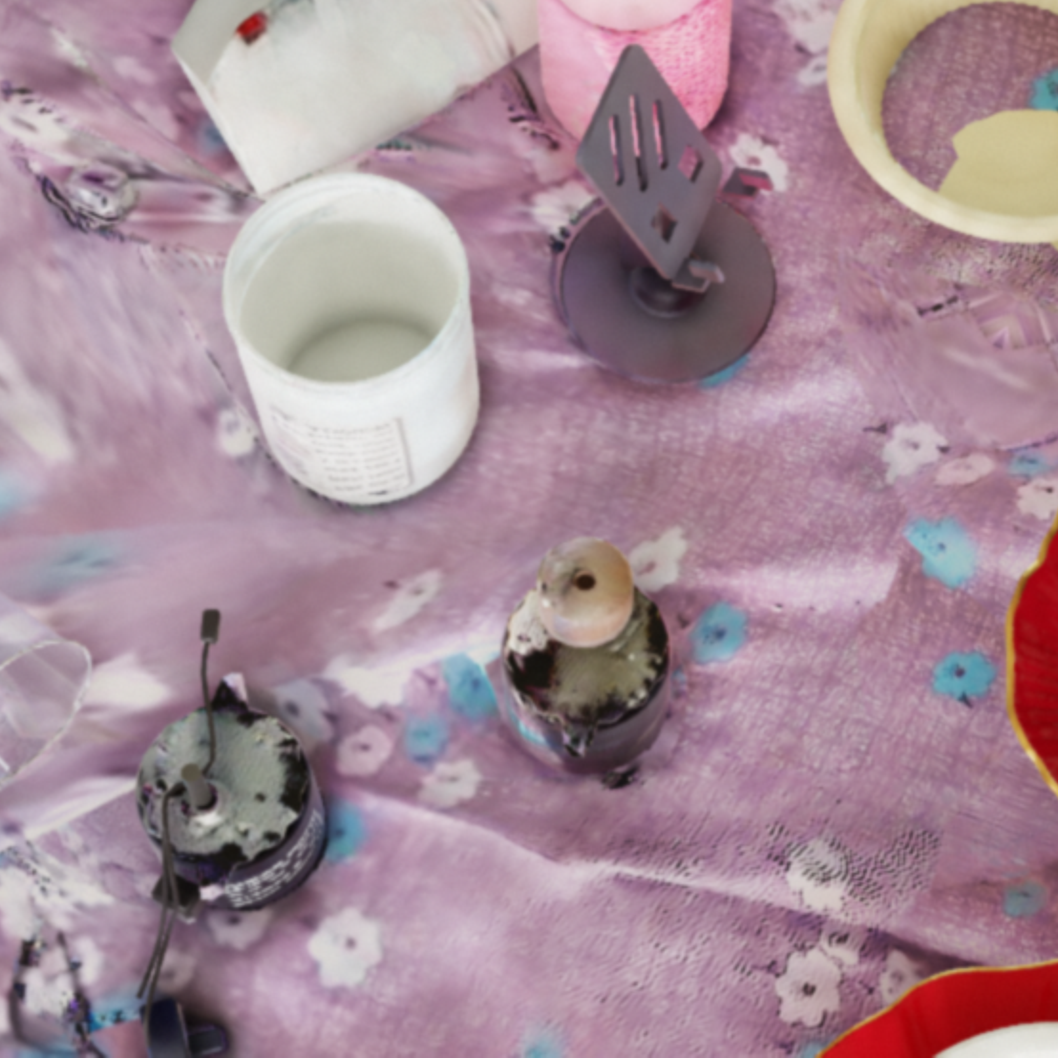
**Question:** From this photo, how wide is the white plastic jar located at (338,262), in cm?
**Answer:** 8.3 centimeters

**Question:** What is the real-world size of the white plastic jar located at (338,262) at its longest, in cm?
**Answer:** 12.8 centimeters

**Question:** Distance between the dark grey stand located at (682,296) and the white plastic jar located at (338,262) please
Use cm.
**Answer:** 13.4 centimeters

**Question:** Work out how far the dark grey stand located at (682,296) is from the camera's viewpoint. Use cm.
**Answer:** 114.5 centimeters

